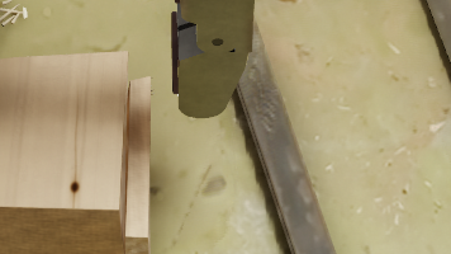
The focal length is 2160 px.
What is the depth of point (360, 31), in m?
1.067
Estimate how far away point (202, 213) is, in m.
1.014
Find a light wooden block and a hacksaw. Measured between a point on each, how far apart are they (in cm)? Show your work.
Light wooden block: pixel (77, 130), depth ≈ 95.2 cm
Hacksaw: pixel (293, 213), depth ≈ 99.5 cm
Difference across the image ≈ 10.7 cm
Depth difference = 99.5 − 95.2 = 4.3 cm
Distance = √(difference across the image² + depth difference²) = √(10.7² + 4.3²) = 11.5 cm
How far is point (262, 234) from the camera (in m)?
1.008
